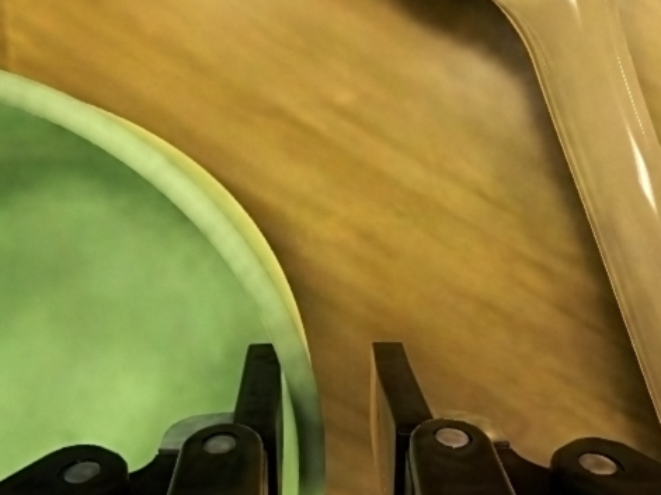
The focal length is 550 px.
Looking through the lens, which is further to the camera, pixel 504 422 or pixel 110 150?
pixel 504 422

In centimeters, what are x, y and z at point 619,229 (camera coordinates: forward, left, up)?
(12.7, -6.6, 0.4)

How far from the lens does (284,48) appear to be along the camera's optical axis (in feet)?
0.461

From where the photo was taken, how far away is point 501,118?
0.142 meters

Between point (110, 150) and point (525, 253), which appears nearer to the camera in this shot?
point (110, 150)

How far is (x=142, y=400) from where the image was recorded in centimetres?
16.2

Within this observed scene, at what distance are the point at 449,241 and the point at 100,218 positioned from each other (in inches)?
3.81

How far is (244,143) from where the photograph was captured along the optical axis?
146 mm

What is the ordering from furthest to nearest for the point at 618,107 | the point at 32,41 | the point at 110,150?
the point at 32,41
the point at 618,107
the point at 110,150

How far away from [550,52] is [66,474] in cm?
11.7

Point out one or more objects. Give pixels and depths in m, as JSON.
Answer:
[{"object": "beige ladle", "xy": [618, 166], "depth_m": 0.123}]

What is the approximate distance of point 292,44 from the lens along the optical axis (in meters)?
0.140

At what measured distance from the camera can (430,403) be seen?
16.0cm

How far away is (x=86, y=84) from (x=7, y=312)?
70mm

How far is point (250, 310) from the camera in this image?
0.494ft

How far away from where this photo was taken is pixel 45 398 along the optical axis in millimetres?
163

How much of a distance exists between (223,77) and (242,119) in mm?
12

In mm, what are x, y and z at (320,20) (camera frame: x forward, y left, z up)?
(139, 3, 58)
